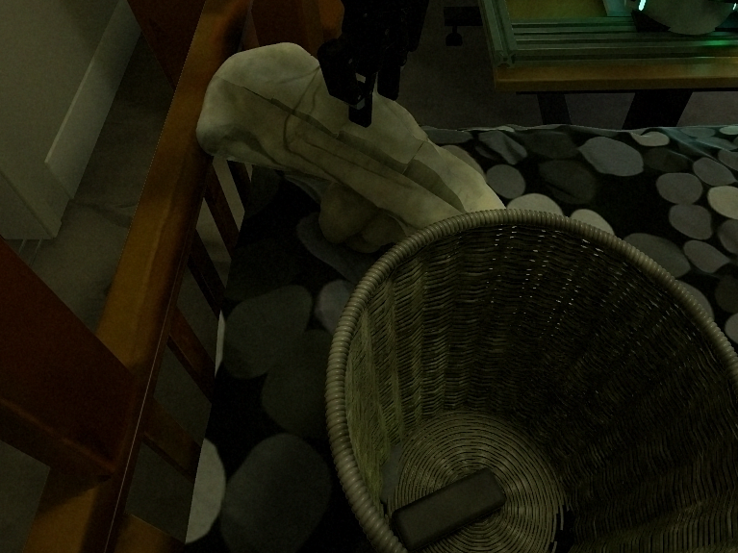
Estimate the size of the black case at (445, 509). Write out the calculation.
Actual size ≈ 10.3 cm
Endpoints: (398, 533), (498, 483)
Apparent size = √((498 − 398)² + (533 − 483)²) = 112 px
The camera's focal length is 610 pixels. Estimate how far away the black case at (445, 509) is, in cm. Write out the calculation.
Distance = focal length × actual size ÷ apparent size = 610 × 10.3 ÷ 112 = 56.1 cm
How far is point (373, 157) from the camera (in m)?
0.65
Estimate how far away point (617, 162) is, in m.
0.84
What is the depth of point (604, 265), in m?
0.48
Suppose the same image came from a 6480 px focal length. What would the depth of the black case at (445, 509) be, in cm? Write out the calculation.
Distance = focal length × actual size ÷ apparent size = 6480 × 10.3 ÷ 112 = 595.9 cm
